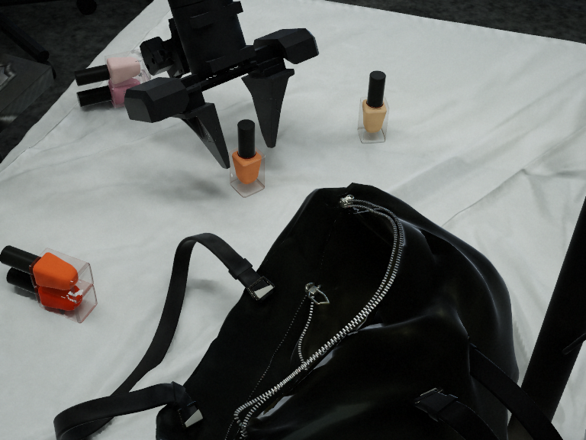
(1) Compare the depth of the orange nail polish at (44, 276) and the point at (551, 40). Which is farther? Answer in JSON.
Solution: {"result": "point at (551, 40)"}
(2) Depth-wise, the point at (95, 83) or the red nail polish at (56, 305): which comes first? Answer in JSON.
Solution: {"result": "red nail polish at (56, 305)"}
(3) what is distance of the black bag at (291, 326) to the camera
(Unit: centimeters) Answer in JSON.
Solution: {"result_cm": 67.2}
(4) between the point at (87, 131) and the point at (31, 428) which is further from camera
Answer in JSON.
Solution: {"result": "point at (87, 131)"}
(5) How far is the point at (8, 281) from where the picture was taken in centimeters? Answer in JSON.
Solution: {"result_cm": 75.2}
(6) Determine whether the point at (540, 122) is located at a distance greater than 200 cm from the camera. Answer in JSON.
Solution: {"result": false}
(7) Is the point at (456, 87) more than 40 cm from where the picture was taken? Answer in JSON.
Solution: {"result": true}
